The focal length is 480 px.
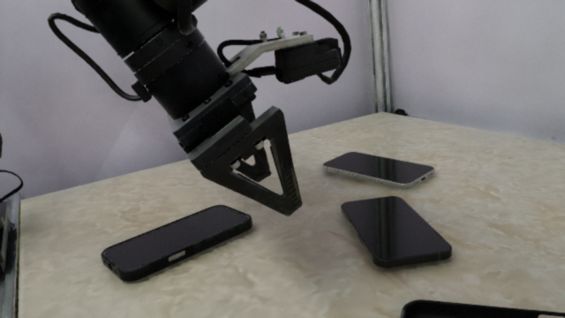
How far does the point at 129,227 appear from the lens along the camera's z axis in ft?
1.900

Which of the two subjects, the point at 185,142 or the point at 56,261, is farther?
the point at 56,261

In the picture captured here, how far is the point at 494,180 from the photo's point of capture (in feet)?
1.912

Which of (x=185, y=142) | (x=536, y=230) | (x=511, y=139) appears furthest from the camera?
(x=511, y=139)

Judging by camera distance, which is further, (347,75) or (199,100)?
(347,75)

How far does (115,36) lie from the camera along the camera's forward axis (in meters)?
0.326

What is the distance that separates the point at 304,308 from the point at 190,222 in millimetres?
207

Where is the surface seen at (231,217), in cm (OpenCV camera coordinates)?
(-5.7, 6.6, 53.6)

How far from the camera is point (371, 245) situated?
17.32 inches

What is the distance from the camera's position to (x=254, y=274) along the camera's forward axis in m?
0.439

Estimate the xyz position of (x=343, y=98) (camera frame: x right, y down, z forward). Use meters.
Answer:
(0.133, -0.131, 1.038)

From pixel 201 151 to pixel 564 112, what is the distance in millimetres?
627

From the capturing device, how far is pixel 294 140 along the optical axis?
883 mm

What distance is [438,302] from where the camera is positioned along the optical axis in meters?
0.343

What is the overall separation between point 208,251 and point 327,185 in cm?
20.7

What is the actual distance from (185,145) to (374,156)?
0.418m

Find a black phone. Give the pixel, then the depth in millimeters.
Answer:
(397, 229), 467 millimeters

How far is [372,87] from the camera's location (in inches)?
41.46
